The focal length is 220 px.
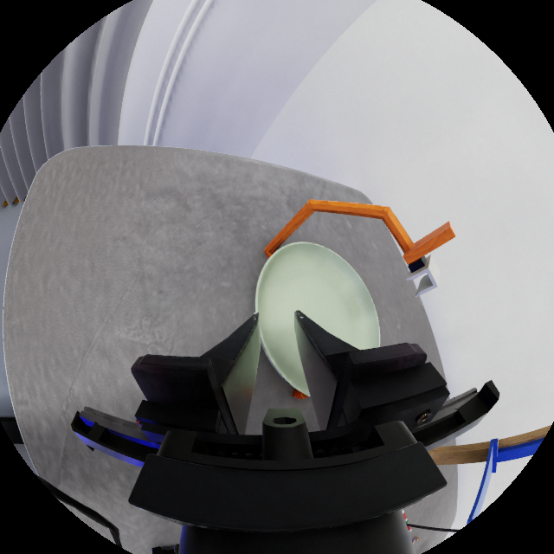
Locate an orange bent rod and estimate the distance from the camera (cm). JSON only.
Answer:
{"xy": [416, 267], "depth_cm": 14.9}

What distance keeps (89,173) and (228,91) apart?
84.1cm

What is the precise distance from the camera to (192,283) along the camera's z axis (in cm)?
20.6

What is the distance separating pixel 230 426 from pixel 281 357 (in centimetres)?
14.9

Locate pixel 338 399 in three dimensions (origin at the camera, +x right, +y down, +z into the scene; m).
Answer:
(0.021, 0.042, 0.063)

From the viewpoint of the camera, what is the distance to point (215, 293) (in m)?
0.214

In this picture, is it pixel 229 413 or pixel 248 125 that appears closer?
pixel 229 413

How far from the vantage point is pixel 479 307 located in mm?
368

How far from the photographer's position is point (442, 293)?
1.486ft

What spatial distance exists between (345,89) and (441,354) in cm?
94.9

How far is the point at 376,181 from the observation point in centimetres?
57.2

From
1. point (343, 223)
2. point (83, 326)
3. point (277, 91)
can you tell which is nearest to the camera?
point (83, 326)

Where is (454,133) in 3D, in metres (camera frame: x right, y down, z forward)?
(0.469, -0.378, 0.337)

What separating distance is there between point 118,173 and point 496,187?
29.19 inches

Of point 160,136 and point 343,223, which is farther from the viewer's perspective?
point 160,136

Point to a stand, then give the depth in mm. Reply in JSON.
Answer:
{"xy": [441, 453], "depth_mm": 198}

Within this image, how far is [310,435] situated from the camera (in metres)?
0.044

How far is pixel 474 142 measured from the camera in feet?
0.985

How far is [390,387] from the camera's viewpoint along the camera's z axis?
4.8cm
